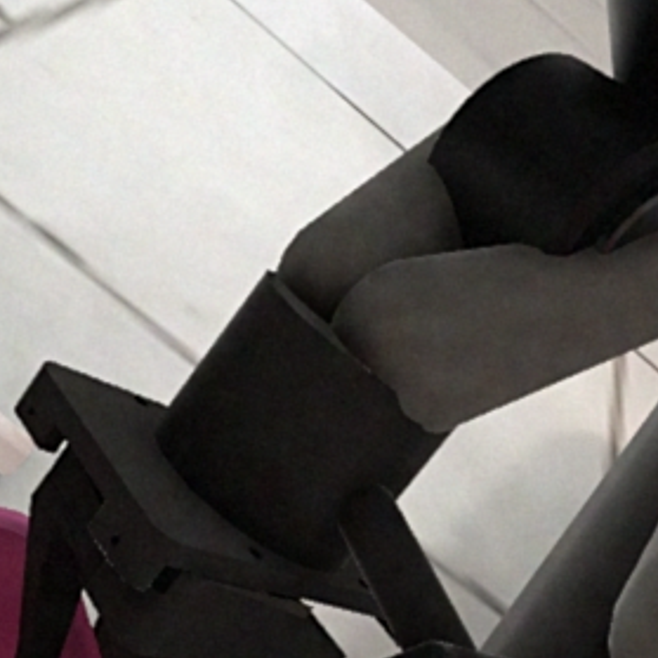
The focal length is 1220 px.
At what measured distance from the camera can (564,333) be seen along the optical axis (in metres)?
0.260

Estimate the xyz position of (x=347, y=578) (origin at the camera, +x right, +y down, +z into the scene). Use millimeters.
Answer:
(4, 58, 282)

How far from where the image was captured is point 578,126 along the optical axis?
0.891 ft

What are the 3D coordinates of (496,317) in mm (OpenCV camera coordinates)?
(35, -2, 257)

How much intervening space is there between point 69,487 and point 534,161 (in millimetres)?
130

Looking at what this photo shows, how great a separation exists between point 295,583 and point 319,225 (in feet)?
0.266

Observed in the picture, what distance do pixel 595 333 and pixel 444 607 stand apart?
66 mm

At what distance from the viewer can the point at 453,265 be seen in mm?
264

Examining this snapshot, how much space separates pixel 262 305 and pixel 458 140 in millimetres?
60

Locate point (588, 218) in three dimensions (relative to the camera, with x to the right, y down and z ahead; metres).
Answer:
(0.054, -0.023, 0.262)

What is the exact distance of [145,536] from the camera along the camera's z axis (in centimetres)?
23.5

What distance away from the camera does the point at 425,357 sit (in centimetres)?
25.5

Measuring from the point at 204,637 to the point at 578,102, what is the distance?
0.468 ft

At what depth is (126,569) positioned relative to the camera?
236 millimetres

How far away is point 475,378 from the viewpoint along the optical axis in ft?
0.848

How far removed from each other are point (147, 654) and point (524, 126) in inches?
5.55

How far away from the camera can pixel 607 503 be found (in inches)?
20.56

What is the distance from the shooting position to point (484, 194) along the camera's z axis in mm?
279
